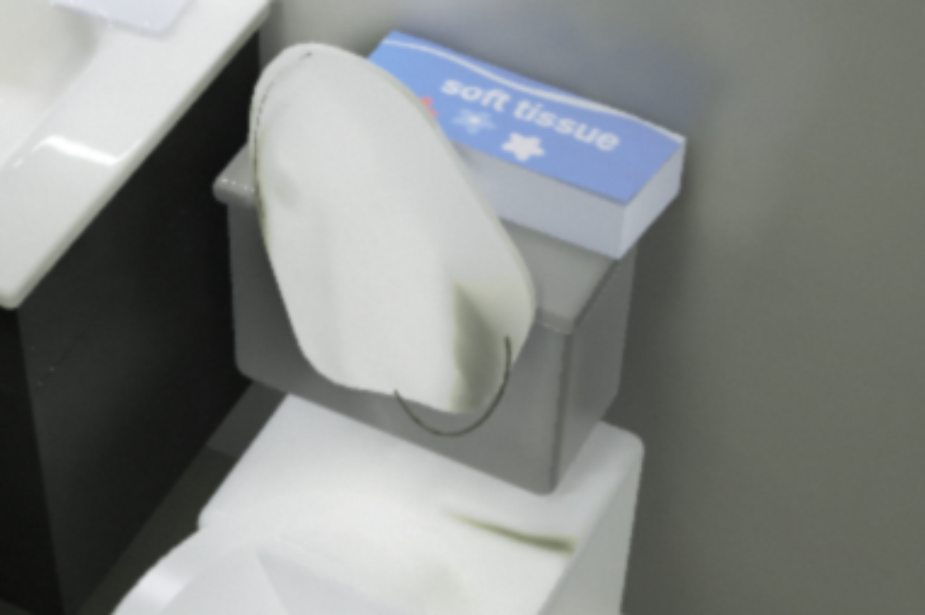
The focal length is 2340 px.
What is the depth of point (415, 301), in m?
2.311
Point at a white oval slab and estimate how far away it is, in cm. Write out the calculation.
Location: (352, 277)
Edges: (266, 70), (477, 408)
Span in pixels = √((477 − 266)² + (408 − 70)²) = 398 px
True span ≈ 40.0 cm
Depth = focal length × true span ÷ span in pixels = 2340 × 40.0 ÷ 398 = 235.2 cm
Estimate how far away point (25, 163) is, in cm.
226.7
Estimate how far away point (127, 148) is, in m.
2.273
